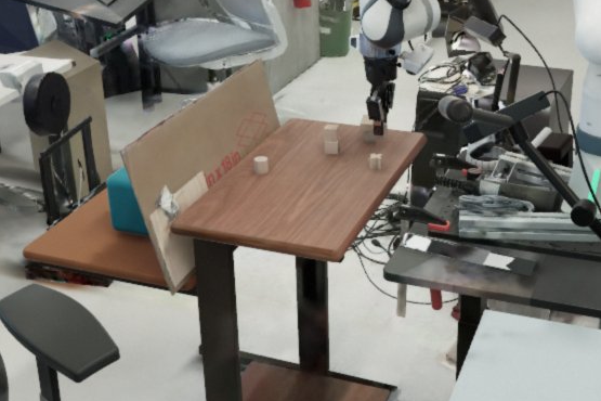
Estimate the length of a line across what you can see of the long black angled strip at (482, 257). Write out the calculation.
Real span ≈ 24.5 cm
Edges: (402, 239), (533, 269)
Apparent span = √((533 - 402)² + (269 - 239)²) = 134 px
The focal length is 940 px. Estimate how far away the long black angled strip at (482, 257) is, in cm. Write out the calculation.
Depth = focal length × real span / apparent span = 940 × 24.5 / 134 = 171.9 cm
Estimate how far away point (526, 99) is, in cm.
152.9
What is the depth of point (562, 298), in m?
1.539
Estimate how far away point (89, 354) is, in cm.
128.6
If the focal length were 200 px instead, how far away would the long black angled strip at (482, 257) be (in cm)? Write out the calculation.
Depth = focal length × real span / apparent span = 200 × 24.5 / 134 = 36.6 cm
